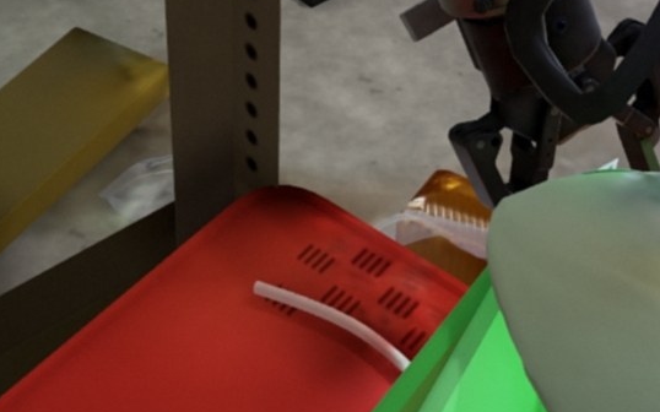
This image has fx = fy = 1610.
- How much is the distance from pixel column 558, row 4 to pixel column 497, row 108?
A) 2 inches B) 3 inches
- B
- Let me know whether pixel column 158, row 350 is farther from the camera than 30 inches.
A) Yes B) No
- A
- Compute the depth of pixel column 536, row 340 in camera coordinates.
A) 17 inches B) 30 inches
- B
- Let me know the depth of pixel column 497, row 108.
A) 38 inches B) 23 inches
- A
- Measure the straight-line distance from pixel column 158, row 350 to pixel column 323, row 259. No need to be exact.
- 5 inches
- Need to know the nearer one: pixel column 323, row 259 or pixel column 395, row 390.
A) pixel column 323, row 259 B) pixel column 395, row 390
- B
